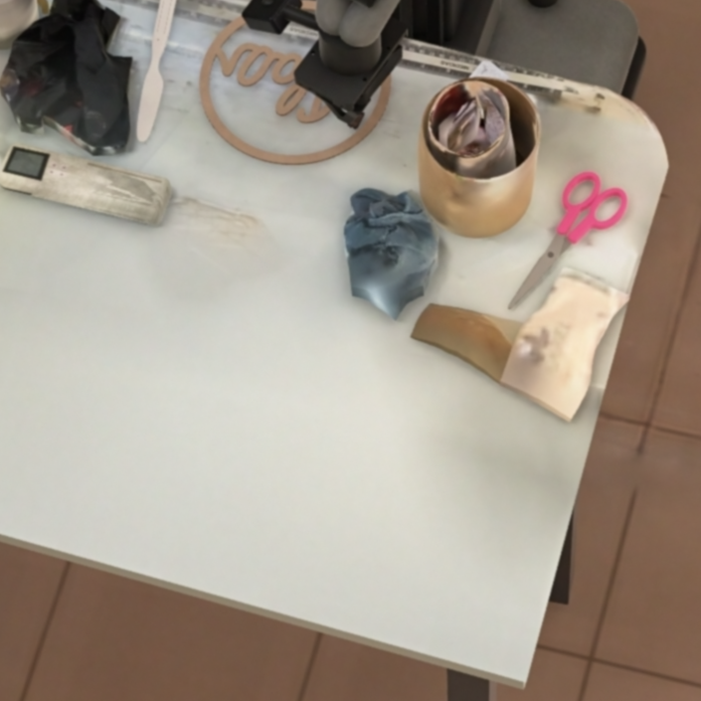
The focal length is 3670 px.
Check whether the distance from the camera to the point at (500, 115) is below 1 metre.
No
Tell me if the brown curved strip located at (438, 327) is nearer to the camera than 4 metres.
Yes
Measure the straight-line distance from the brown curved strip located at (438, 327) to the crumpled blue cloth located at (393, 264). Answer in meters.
0.07 metres
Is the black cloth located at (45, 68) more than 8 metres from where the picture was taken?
No
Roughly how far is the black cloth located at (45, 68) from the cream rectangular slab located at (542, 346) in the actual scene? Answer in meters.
0.56 metres
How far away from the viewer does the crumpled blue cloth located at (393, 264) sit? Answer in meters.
3.41 metres
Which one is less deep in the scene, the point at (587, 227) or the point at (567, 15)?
The point at (587, 227)
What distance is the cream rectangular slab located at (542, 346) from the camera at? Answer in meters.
3.38 metres
